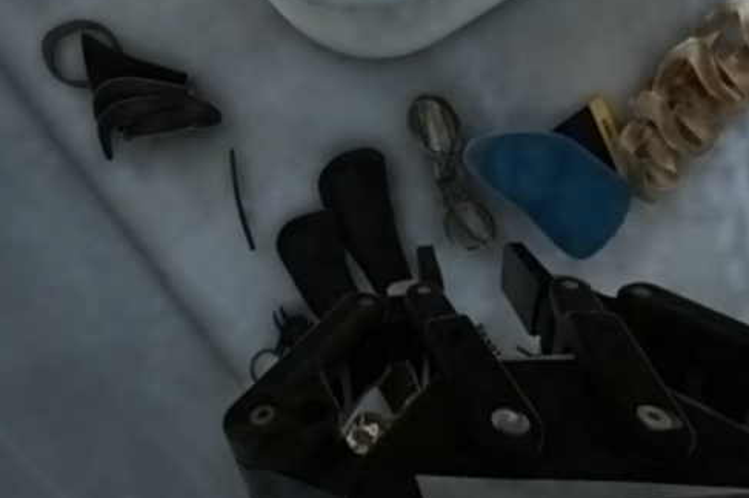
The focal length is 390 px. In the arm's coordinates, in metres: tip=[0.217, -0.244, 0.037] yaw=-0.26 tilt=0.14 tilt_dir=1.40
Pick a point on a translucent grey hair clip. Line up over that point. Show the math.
Translucent grey hair clip: pixel (431, 108)
Going straight down, the gripper lands at: (456, 246)
Offset right in the picture ≈ -0.012 m
Offset up in the picture ≈ 0.065 m
Picture right, in the arm's axes = (cos(yaw), sin(yaw)) = (cos(-0.26), sin(-0.26)) = (0.966, -0.257)
Picture up, in the arm's axes = (-sin(yaw), cos(yaw)) = (0.257, 0.966)
Move = offset right * picture right + offset up * picture up = -0.012 * (0.966, -0.257) + 0.065 * (0.257, 0.966) = (0.005, 0.066) m
Target = tip + move = (0.217, -0.244) + (0.005, 0.066) = (0.222, -0.178) m
Length of the move = sqrt(0.005^2 + 0.066^2) = 0.066 m
Lined up before the move (within 0.02 m)? 0.066 >= 0.02, so no
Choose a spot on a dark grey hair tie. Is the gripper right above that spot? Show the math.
Dark grey hair tie: pixel (51, 43)
Going straight down, the gripper lands at: (456, 246)
Offset right in the picture ≈ -0.186 m
Offset up in the picture ≈ 0.100 m
Picture right, in the arm's axes = (cos(yaw), sin(yaw)) = (cos(-0.26), sin(-0.26)) = (0.966, -0.257)
Picture up, in the arm's axes = (-sin(yaw), cos(yaw)) = (0.257, 0.966)
Move = offset right * picture right + offset up * picture up = -0.186 * (0.966, -0.257) + 0.100 * (0.257, 0.966) = (-0.154, 0.144) m
Target = tip + move = (0.217, -0.244) + (-0.154, 0.144) = (0.063, -0.100) m
Length of the move = sqrt((-0.154)^2 + 0.144^2) = 0.211 m
Lined up (within 0.02 m)? 0.211 >= 0.02, so no
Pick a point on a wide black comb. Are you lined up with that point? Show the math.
Wide black comb: pixel (357, 208)
Going straight down, the gripper lands at: (456, 246)
Offset right in the picture ≈ -0.049 m
Offset up in the picture ≈ 0.020 m
Picture right, in the arm's axes = (cos(yaw), sin(yaw)) = (cos(-0.26), sin(-0.26)) = (0.966, -0.257)
Picture up, in the arm's axes = (-sin(yaw), cos(yaw)) = (0.257, 0.966)
Move = offset right * picture right + offset up * picture up = -0.049 * (0.966, -0.257) + 0.020 * (0.257, 0.966) = (-0.042, 0.032) m
Target = tip + move = (0.217, -0.244) + (-0.042, 0.032) = (0.175, -0.212) m
Length of the move = sqrt((-0.042)^2 + 0.032^2) = 0.053 m
Lined up (within 0.02 m)? 0.053 >= 0.02, so no
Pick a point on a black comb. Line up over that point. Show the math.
Black comb: pixel (312, 258)
Going straight down, the gripper lands at: (456, 246)
Offset right in the picture ≈ -0.073 m
Offset up in the picture ≈ -0.005 m
Picture right, in the arm's axes = (cos(yaw), sin(yaw)) = (cos(-0.26), sin(-0.26)) = (0.966, -0.257)
Picture up, in the arm's axes = (-sin(yaw), cos(yaw)) = (0.257, 0.966)
Move = offset right * picture right + offset up * picture up = -0.073 * (0.966, -0.257) + (-0.005) * (0.257, 0.966) = (-0.072, 0.014) m
Target = tip + move = (0.217, -0.244) + (-0.072, 0.014) = (0.145, -0.230) m
Length of the move = sqrt((-0.072)^2 + 0.014^2) = 0.073 m
Lined up before the move (within 0.02 m)? 0.073 >= 0.02, so no
